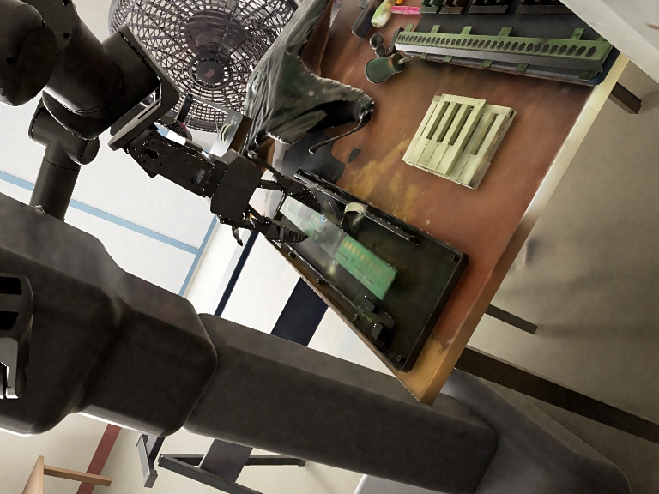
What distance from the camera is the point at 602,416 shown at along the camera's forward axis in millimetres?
717

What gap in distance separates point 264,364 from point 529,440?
1.657 feet

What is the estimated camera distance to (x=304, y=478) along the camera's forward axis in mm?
2021

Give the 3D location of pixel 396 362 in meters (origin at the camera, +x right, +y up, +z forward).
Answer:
(0.066, -0.114, 0.601)

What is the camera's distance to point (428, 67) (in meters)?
0.780

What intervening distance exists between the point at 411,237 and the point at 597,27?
284 millimetres

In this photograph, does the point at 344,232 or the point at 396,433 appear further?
the point at 396,433

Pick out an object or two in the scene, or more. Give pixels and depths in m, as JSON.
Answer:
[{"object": "green stubby screwdriver", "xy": [376, 69], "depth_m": 0.844}, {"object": "long green circuit board", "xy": [359, 255], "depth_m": 0.710}, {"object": "green perforated bar", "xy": [536, 50], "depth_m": 0.558}]

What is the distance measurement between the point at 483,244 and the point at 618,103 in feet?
3.472

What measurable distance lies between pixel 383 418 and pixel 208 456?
880mm

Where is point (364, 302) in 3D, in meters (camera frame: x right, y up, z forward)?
(0.039, -0.061, 0.674)

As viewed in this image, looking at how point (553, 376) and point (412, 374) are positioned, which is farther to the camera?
point (553, 376)

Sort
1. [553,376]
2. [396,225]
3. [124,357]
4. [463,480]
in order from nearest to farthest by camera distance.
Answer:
[396,225] → [124,357] → [463,480] → [553,376]

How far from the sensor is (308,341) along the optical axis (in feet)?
5.577

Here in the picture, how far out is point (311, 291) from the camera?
167.4cm

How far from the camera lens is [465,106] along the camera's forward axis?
25.12 inches

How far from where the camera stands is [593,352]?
129.6 centimetres

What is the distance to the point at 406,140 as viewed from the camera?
0.759 m
